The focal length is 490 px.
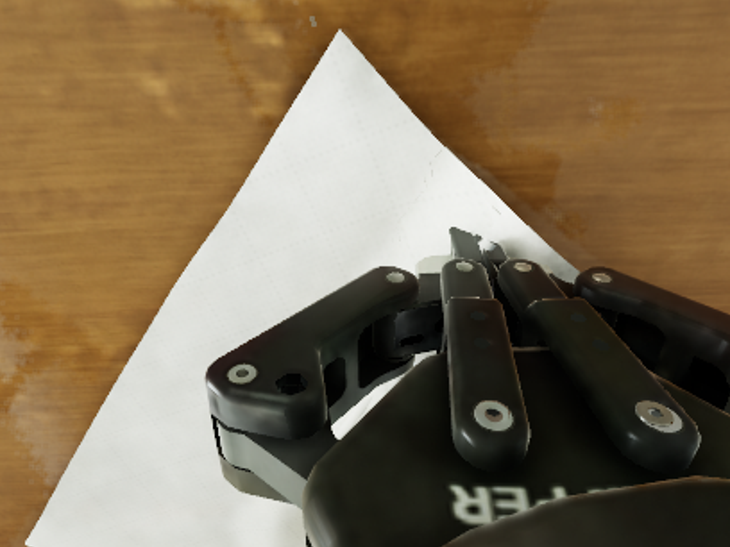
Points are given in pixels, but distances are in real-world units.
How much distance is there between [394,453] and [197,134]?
126 mm

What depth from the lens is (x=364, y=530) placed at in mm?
66

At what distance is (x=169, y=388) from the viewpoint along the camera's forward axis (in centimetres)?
20.7

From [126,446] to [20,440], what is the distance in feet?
0.157

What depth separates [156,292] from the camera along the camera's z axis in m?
0.189

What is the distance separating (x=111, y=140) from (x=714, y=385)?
0.609ft

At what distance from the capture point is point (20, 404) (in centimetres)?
21.5

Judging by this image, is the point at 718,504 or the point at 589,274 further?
the point at 589,274

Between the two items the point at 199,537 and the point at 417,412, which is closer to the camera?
the point at 417,412

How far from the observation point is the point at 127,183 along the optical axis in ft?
0.557

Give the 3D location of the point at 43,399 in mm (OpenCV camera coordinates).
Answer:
(-136, 54, 213)

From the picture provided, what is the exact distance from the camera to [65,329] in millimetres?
197

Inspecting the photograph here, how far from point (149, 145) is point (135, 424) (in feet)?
0.402

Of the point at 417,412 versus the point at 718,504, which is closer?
the point at 718,504

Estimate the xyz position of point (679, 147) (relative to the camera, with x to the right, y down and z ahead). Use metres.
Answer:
(0.104, -0.041, 0.161)

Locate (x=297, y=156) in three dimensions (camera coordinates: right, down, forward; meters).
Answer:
(-0.022, -0.038, 0.161)

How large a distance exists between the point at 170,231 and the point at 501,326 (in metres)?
0.128

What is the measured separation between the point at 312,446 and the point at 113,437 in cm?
17.1

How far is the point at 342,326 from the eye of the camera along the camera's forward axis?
106 mm

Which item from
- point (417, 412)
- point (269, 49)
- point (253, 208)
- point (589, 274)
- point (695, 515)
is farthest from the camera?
point (253, 208)

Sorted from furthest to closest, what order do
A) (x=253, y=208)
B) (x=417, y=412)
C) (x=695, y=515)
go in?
1. (x=253, y=208)
2. (x=417, y=412)
3. (x=695, y=515)

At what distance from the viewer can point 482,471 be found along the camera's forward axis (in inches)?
2.93

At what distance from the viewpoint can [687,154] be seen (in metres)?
0.162
